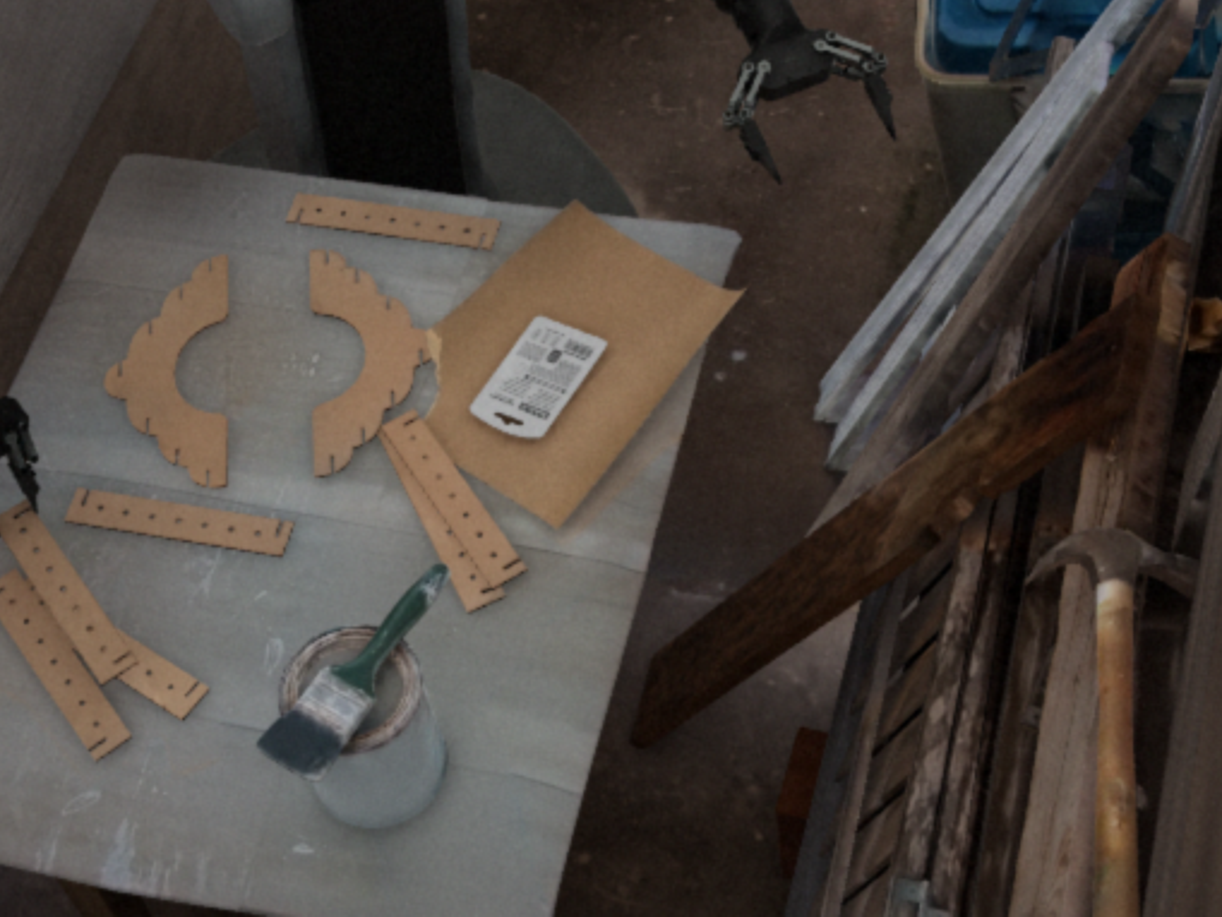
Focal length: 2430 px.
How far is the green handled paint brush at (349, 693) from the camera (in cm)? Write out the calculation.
True size ≈ 17.9 cm
Opposite edges: (283, 767), (441, 591)
Size in pixels = √((441 − 283)² + (767 − 591)²) = 237 px
Distance = focal length × true size ÷ size in pixels = 2430 × 17.9 ÷ 237 = 183.5 cm
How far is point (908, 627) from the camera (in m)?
2.369
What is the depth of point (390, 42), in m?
2.389
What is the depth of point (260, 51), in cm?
239.5
